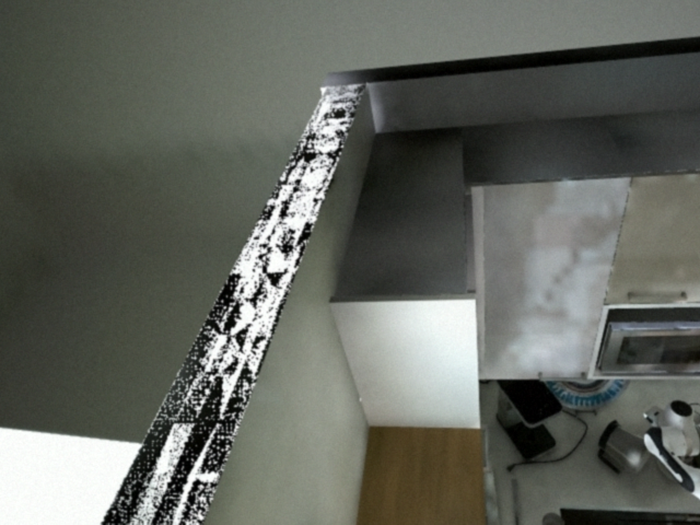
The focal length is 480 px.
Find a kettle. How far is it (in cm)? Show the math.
Pixel: (633, 456)
Opposite edges: (611, 468), (633, 432)
Span in the image = √((633 − 611)² + (468 − 432)²) = 42 px
Real span ≈ 18.6 cm
Distance from the camera = focal length × real span / span in the image = 480 × 18.6 / 42 = 212.6 cm
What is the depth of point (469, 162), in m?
1.431
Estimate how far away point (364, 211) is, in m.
1.306
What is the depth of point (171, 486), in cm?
59.6
